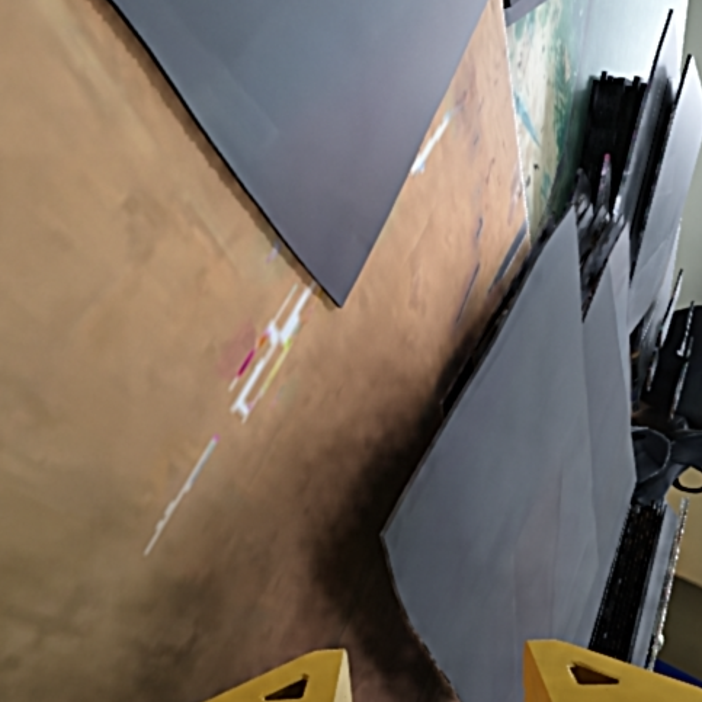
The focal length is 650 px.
viewer distance to the surface at (598, 173): 40.1 cm
the surface at (256, 682) vs the surface at (678, 183) closest: The surface at (256, 682)
the surface at (345, 465) z distance from camera: 19.0 cm
the surface at (477, 650) observed depth: 20.9 cm
3D dist the surface at (598, 173) to the surface at (256, 682): 39.3 cm
the surface at (518, 198) distance from viewpoint: 27.2 cm
